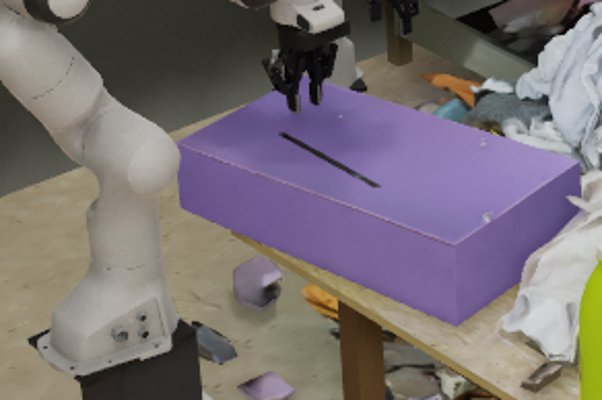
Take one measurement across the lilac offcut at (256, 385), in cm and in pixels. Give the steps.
True span ≈ 10.7 cm
Edge pixels: (239, 385), (288, 385)
Span in the image = 288 − 239 = 49 px
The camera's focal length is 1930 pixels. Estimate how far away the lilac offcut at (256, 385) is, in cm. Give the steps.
Distance from the camera = focal length × true span / span in the image = 1930 × 10.7 / 49 = 421.4 cm
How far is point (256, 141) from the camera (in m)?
3.382
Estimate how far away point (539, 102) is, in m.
3.669
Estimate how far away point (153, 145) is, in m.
2.865
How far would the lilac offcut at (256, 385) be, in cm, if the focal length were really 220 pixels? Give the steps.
Distance from the camera = focal length × true span / span in the image = 220 × 10.7 / 49 = 48.0 cm
